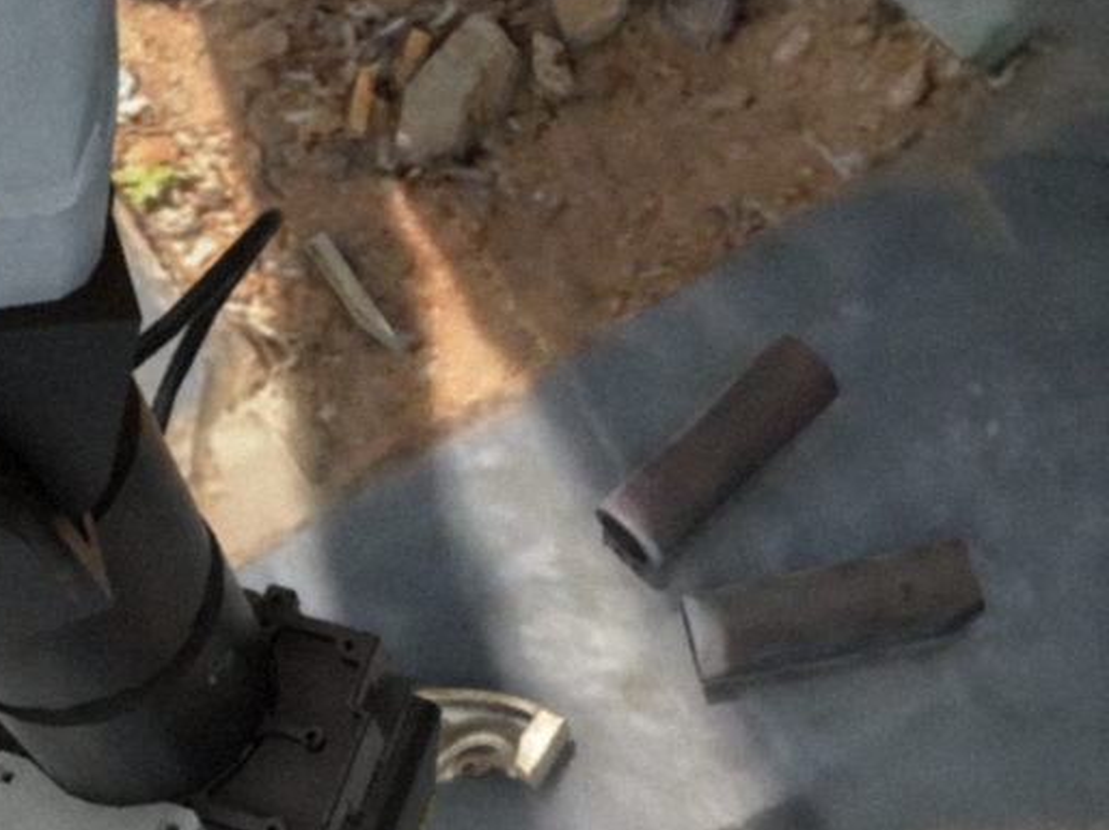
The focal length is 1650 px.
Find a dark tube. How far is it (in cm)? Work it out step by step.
Location: (721, 462)
Opposite edges: (619, 546), (818, 355)
Apparent size = √((818 − 619)² + (546 − 355)²) = 276 px
Real size ≈ 8.2 cm
Depth = focal length × real size ÷ apparent size = 1650 × 8.2 ÷ 276 = 49.0 cm
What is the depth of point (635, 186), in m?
0.583
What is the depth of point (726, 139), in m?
0.582
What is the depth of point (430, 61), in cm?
60.0
